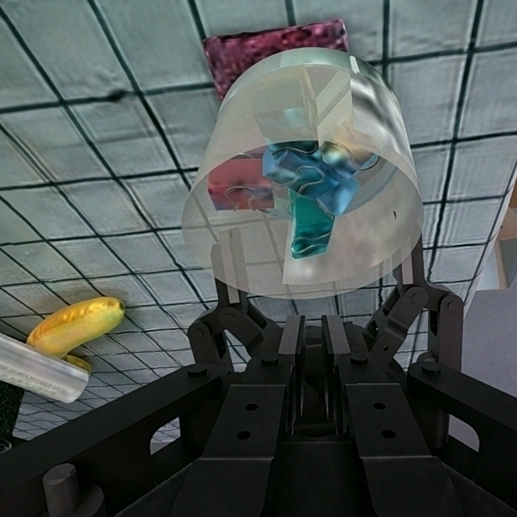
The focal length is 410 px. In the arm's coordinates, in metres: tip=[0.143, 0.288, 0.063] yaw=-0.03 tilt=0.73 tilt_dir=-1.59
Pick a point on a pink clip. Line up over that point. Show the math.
Pink clip: pixel (243, 190)
Where the gripper would land: (311, 199)
Gap right in the picture ~ -0.029 m
Gap up in the picture ~ 0.012 m
Picture right, in the arm's axes = (cos(yaw), sin(yaw)) = (cos(-0.03), sin(-0.03)) = (1.000, -0.030)
Picture up, in the arm's axes = (-sin(yaw), cos(yaw)) = (0.030, 1.000)
Move = gap right * picture right + gap up * picture up = -0.029 * (1.000, -0.030) + 0.012 * (0.030, 1.000) = (-0.029, 0.013) m
Goal = tip + move = (0.143, 0.288) + (-0.029, 0.013) = (0.114, 0.301) m
Length of the move = sqrt((-0.029)**2 + 0.013**2) = 0.032 m
Lined up before moving (within 0.02 m)? 0.032 >= 0.02, so no
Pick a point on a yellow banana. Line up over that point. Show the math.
Yellow banana: pixel (92, 320)
Where the gripper would land: (311, 199)
Gap right in the picture ~ -0.176 m
Gap up in the picture ~ -0.153 m
Picture right, in the arm's axes = (cos(yaw), sin(yaw)) = (cos(-0.03), sin(-0.03)) = (1.000, -0.030)
Picture up, in the arm's axes = (-sin(yaw), cos(yaw)) = (0.030, 1.000)
Move = gap right * picture right + gap up * picture up = -0.176 * (1.000, -0.030) + (-0.153) * (0.030, 1.000) = (-0.181, -0.148) m
Goal = tip + move = (0.143, 0.288) + (-0.181, -0.148) = (-0.038, 0.140) m
Length of the move = sqrt((-0.181)**2 + (-0.148)**2) = 0.234 m
Lined up before moving (within 0.02 m)? 0.234 >= 0.02, so no
